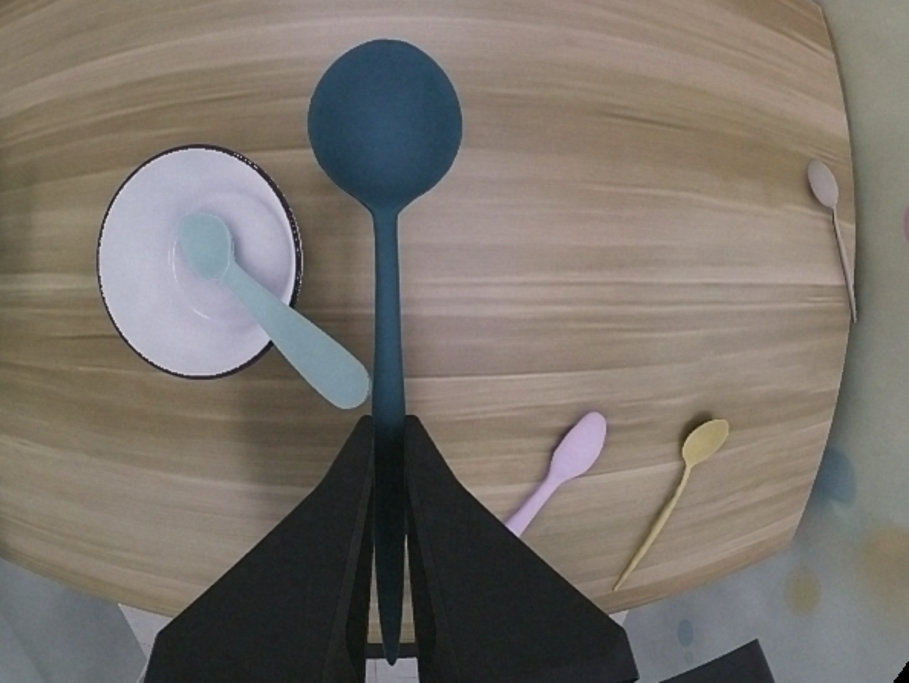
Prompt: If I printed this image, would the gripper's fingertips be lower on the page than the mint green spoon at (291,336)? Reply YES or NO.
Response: YES

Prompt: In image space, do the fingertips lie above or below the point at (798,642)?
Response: above

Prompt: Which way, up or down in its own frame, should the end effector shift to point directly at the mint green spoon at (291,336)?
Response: down

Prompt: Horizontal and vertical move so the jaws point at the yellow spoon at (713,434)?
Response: right: 248 millimeters; down: 133 millimeters

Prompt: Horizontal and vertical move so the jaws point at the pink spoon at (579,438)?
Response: right: 123 millimeters; down: 119 millimeters

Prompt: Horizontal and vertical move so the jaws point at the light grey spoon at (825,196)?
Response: right: 372 millimeters; up: 48 millimeters

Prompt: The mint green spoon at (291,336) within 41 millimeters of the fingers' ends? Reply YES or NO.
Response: NO

